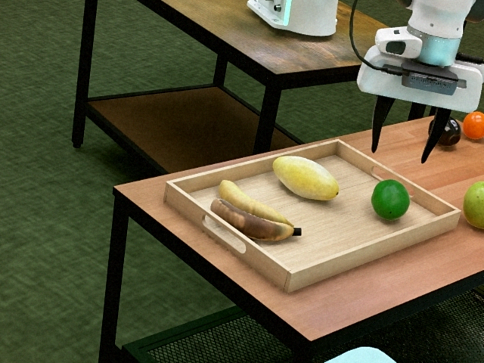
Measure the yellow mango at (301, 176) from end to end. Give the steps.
Actual span ≈ 12.8 cm
Edges: (273, 162), (338, 194)
Span in the image = √((338 - 273)² + (194 - 162)²) = 72 px
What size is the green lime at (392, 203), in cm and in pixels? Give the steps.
Actual span ≈ 7.1 cm
Edges: (378, 182), (401, 216)
Span in the image = √((401 - 378)² + (216 - 182)²) = 41 px
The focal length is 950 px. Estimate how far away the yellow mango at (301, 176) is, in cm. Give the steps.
Distance from the camera = focal length × actual span / span in the image = 950 × 12.8 / 72 = 168.9 cm
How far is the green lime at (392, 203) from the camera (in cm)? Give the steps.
Distance from the camera = focal length × actual span / span in the image = 950 × 7.1 / 41 = 164.5 cm
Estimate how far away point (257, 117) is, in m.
2.729
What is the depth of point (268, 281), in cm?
142.0
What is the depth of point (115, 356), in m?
1.723
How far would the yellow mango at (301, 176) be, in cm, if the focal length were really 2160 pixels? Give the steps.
Distance from the camera = focal length × actual span / span in the image = 2160 × 12.8 / 72 = 384.0 cm
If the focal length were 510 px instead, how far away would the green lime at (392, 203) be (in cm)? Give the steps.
Distance from the camera = focal length × actual span / span in the image = 510 × 7.1 / 41 = 88.3 cm
